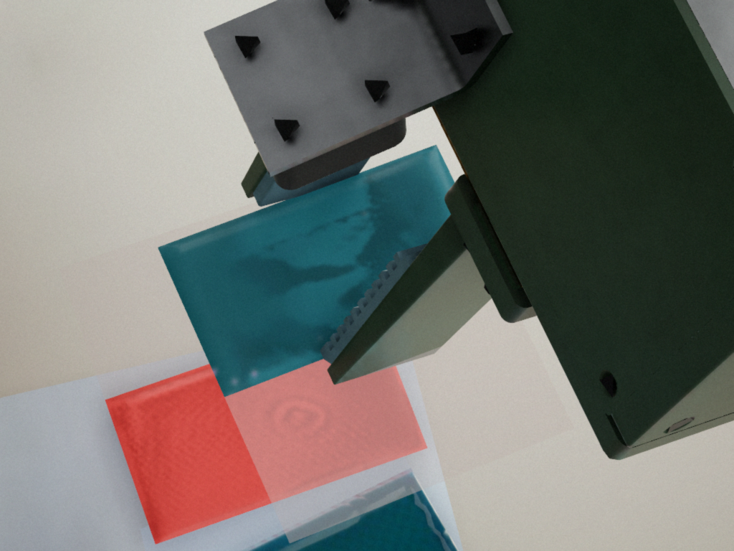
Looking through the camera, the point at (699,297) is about thirty-nine centimetres away.
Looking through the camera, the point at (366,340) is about fifty centimetres away.
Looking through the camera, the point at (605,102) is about forty centimetres away.
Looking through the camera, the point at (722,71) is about thirty-seven centimetres away.
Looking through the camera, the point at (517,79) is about forty-two centimetres away.
